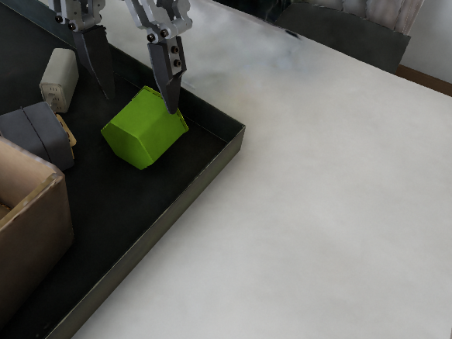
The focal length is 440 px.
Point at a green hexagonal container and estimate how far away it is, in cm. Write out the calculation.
Pixel: (153, 130)
Endpoints: (122, 109), (164, 151)
Apparent size = √((164 - 122)² + (151 - 109)²) = 59 px
True size ≈ 4.7 cm
Distance = focal length · true size / apparent size = 440 · 4.7 / 59 = 35.1 cm
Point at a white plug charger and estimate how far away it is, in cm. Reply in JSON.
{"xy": [58, 94], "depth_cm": 36.7}
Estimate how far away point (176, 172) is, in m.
0.369
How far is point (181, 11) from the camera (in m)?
0.292
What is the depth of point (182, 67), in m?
0.315
